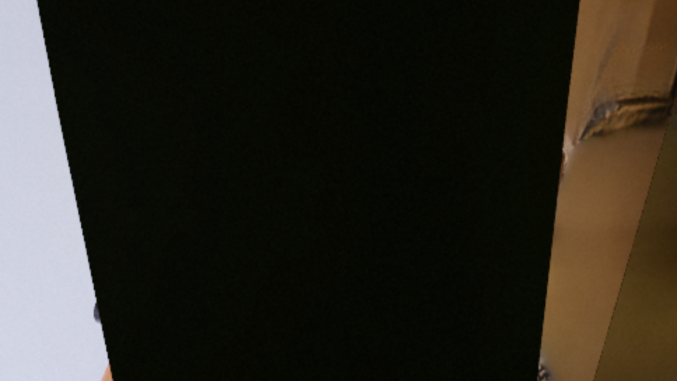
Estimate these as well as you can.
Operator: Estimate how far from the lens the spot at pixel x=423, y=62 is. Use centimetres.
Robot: 3.8 cm.
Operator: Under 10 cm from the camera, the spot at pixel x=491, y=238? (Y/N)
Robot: Y.
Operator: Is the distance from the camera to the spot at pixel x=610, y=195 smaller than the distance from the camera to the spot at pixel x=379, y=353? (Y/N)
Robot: N.
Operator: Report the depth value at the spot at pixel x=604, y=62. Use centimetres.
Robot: 29.1 cm.
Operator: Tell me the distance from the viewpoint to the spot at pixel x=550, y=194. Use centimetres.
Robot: 4.1 cm.
